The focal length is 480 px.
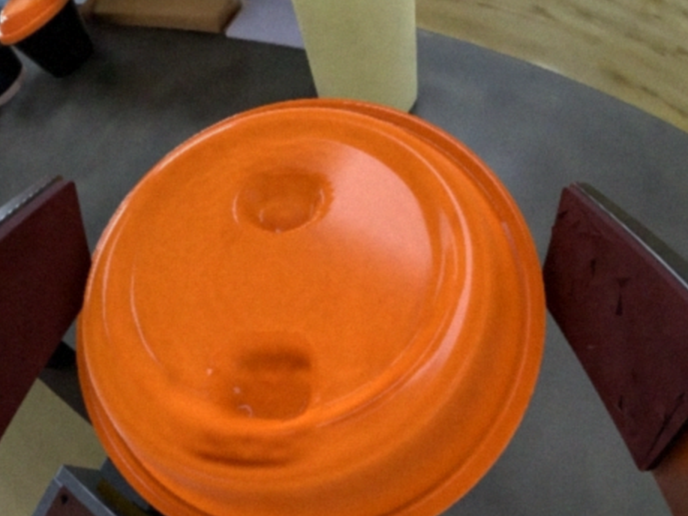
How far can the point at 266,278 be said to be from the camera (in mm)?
73

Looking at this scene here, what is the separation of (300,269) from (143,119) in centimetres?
35.6

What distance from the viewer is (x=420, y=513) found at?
0.064m

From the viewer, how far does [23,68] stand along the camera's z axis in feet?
1.408

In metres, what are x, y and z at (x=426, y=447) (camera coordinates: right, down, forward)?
(0.011, 0.025, 0.059)

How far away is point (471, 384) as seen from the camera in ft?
0.200

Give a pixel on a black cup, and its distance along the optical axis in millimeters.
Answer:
(69,38), 383 millimeters

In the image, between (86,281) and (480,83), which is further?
(480,83)

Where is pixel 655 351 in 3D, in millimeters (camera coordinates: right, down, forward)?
(37, 10, 48)

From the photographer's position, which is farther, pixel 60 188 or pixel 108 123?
pixel 108 123

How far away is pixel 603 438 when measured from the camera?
0.229 meters

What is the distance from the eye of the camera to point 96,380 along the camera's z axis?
0.211 ft

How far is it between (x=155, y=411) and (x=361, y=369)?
30mm

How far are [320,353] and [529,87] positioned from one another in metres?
0.330

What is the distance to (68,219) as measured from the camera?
70 millimetres

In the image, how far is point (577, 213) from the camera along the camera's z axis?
69mm

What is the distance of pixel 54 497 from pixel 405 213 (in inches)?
6.62

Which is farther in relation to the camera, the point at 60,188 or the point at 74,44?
the point at 74,44
